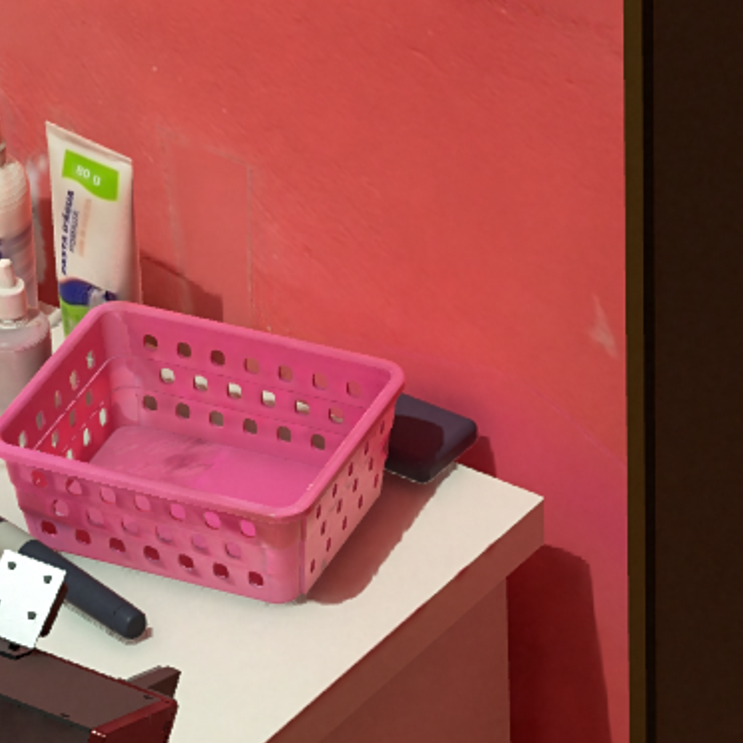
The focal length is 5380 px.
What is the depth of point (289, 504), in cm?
239.4
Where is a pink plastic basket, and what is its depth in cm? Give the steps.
Location: (180, 508)
Endpoints: (10, 404), (380, 493)
Span in the image = √((380 - 10)² + (493 - 404)²) = 381 px
Real span ≈ 16.9 cm
Depth = focal length × real span / span in the image = 5380 × 16.9 / 381 = 238.6 cm
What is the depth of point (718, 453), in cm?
182.4
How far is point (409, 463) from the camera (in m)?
2.396
